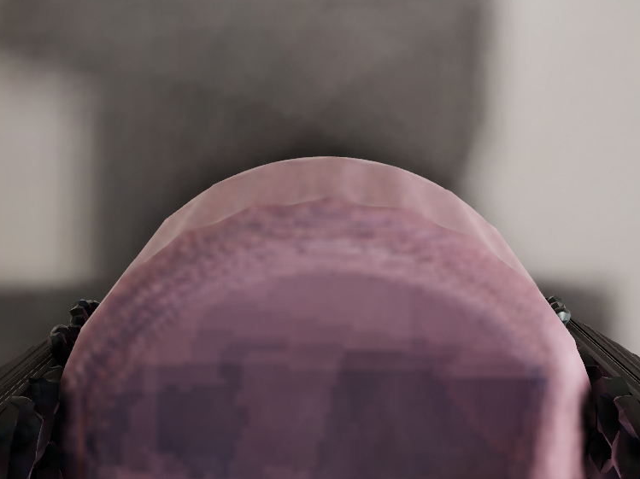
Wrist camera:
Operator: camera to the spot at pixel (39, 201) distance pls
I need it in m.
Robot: I'd estimate 0.105 m.
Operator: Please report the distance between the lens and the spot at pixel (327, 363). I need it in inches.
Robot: 2.7 in, roughly.
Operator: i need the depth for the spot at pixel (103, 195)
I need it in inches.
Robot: Somewhere near 4.1 in.
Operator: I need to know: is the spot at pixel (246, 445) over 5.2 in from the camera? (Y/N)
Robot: N
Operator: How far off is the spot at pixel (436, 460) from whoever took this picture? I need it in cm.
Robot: I'd say 7.2 cm.
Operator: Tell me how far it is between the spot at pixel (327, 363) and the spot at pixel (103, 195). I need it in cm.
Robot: Best guess: 5.0 cm.
